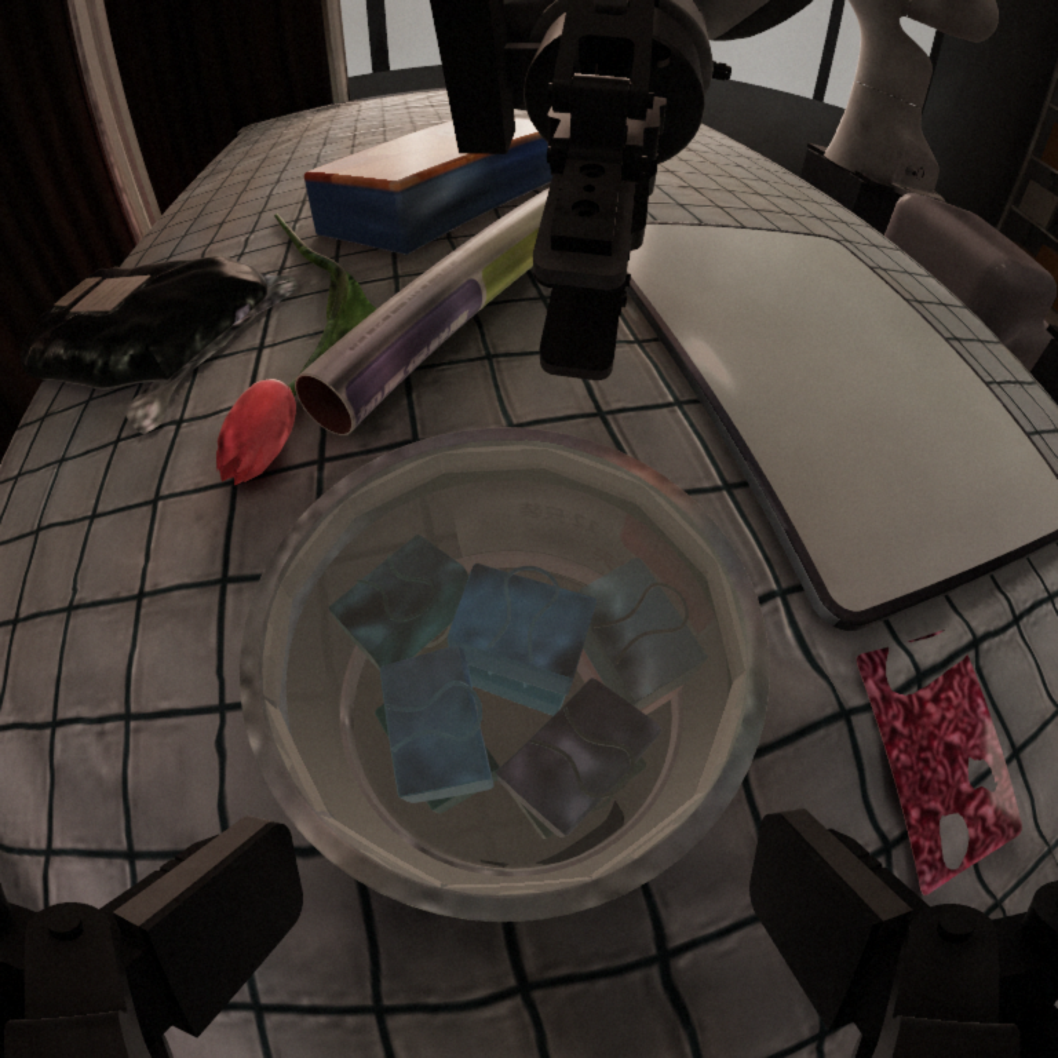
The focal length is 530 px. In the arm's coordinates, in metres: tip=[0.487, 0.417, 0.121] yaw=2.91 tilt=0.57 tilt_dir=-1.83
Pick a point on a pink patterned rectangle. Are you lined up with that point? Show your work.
Pink patterned rectangle: pixel (937, 785)
Spot straight below the gripper: (523, 854)
Gap right in the picture ~ 0.136 m
Gap up in the picture ~ 0.001 m
Picture right, in the arm's axes = (cos(yaw), sin(yaw)) = (cos(2.91), sin(2.91)) = (-0.973, 0.230)
Picture up, in the arm's axes = (-sin(yaw), cos(yaw)) = (-0.230, -0.973)
Move = gap right * picture right + gap up * picture up = 0.136 * (-0.973, 0.230) + 0.001 * (-0.230, -0.973) = (-0.133, 0.030) m
Target = tip + move = (0.487, 0.417) + (-0.133, 0.030) = (0.354, 0.447) m
Distance to move = sqrt((-0.133)**2 + 0.030**2) = 0.136 m
Lined up (within 0.02 m)? 0.136 >= 0.02, so no
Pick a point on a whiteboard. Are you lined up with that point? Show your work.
Whiteboard: pixel (849, 488)
Spot straight below the gripper: (523, 854)
Gap right in the picture ~ 0.131 m
Gap up in the picture ~ 0.120 m
Picture right, in the arm's axes = (cos(yaw), sin(yaw)) = (cos(2.91), sin(2.91)) = (-0.973, 0.230)
Picture up, in the arm's axes = (-sin(yaw), cos(yaw)) = (-0.230, -0.973)
Move = gap right * picture right + gap up * picture up = 0.131 * (-0.973, 0.230) + 0.120 * (-0.230, -0.973) = (-0.155, -0.087) m
Target = tip + move = (0.487, 0.417) + (-0.155, -0.087) = (0.332, 0.330) m
Distance to move = sqrt((-0.155)**2 + (-0.087)**2) = 0.178 m
Lined up (within 0.02 m)? 0.178 >= 0.02, so no
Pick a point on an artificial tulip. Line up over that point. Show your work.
Artificial tulip: pixel (267, 411)
Spot straight below the gripper: (523, 854)
Gap right in the picture ~ -0.097 m
Gap up in the picture ~ 0.141 m
Picture right, in the arm's axes = (cos(yaw), sin(yaw)) = (cos(2.91), sin(2.91)) = (-0.973, 0.230)
Picture up, in the arm's axes = (-sin(yaw), cos(yaw)) = (-0.230, -0.973)
Move = gap right * picture right + gap up * picture up = -0.097 * (-0.973, 0.230) + 0.141 * (-0.230, -0.973) = (0.062, -0.160) m
Target = tip + move = (0.487, 0.417) + (0.062, -0.160) = (0.549, 0.257) m
Distance to move = sqrt(0.062**2 + (-0.160)**2) = 0.172 m
Lined up before the move (within 0.02 m)? 0.172 >= 0.02, so no
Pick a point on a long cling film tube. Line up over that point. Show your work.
Long cling film tube: pixel (407, 321)
Spot straight below the gripper: (523, 854)
Gap right in the picture ~ -0.048 m
Gap up in the picture ~ 0.187 m
Picture right, in the arm's axes = (cos(yaw), sin(yaw)) = (cos(2.91), sin(2.91)) = (-0.973, 0.230)
Picture up, in the arm's axes = (-sin(yaw), cos(yaw)) = (-0.230, -0.973)
Move = gap right * picture right + gap up * picture up = -0.048 * (-0.973, 0.230) + 0.187 * (-0.230, -0.973) = (0.004, -0.193) m
Target = tip + move = (0.487, 0.417) + (0.004, -0.193) = (0.491, 0.224) m
Distance to move = sqrt(0.004**2 + (-0.193)**2) = 0.193 m
Lined up before the move (within 0.02 m)? 0.193 >= 0.02, so no
